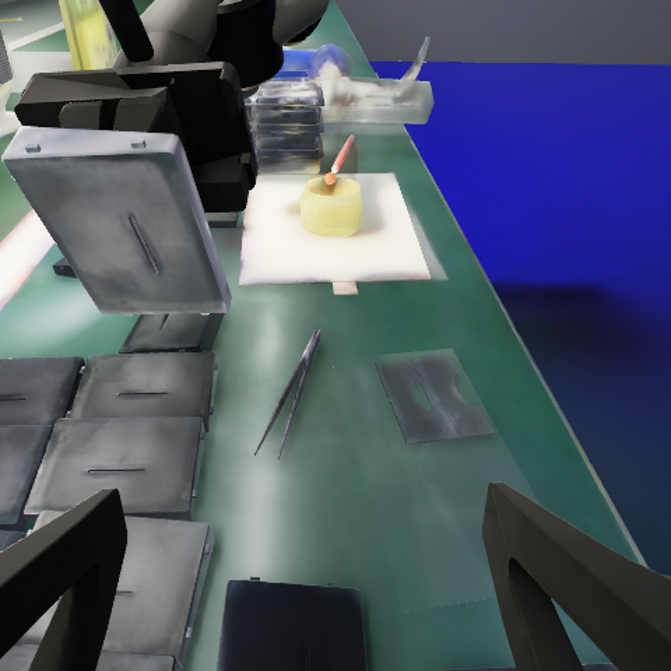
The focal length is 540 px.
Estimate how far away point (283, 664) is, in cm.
19.9
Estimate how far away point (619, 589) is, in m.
0.07
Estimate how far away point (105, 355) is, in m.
0.34
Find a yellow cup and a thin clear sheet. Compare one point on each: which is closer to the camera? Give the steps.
Yellow cup: pixel (334, 220), depth: about 49.2 cm
Thin clear sheet: pixel (403, 457), depth: about 29.2 cm
Comparison: 29.2 < 49.2
Answer: thin clear sheet
